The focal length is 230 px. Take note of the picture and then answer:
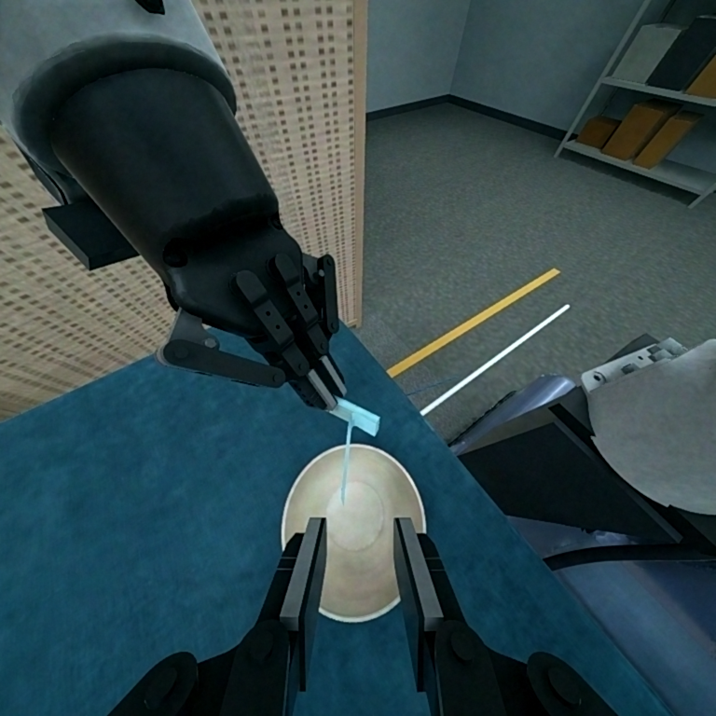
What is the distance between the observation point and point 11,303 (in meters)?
0.426

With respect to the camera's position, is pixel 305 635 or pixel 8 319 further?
pixel 8 319

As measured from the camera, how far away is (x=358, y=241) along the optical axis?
82.5cm

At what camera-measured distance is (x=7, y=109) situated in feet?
0.242

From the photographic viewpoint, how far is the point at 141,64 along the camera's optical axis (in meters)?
0.079

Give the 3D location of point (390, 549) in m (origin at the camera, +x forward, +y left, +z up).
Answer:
(0.210, -0.030, -0.176)

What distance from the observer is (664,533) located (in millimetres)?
234

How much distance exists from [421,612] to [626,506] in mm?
355

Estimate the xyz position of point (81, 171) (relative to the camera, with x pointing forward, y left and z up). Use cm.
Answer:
(8.6, 10.5, 7.1)

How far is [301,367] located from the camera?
0.146 metres

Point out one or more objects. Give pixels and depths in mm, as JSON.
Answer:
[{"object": "light blue bent strip", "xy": [360, 421], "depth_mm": 173}]

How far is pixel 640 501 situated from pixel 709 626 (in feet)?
0.727

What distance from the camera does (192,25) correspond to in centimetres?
8.5

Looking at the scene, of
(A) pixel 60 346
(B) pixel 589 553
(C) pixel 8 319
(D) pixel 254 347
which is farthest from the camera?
(A) pixel 60 346

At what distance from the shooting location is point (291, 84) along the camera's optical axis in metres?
0.459

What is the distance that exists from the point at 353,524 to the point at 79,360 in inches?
29.99

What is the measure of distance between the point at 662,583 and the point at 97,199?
0.663 m

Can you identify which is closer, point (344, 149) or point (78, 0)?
point (78, 0)
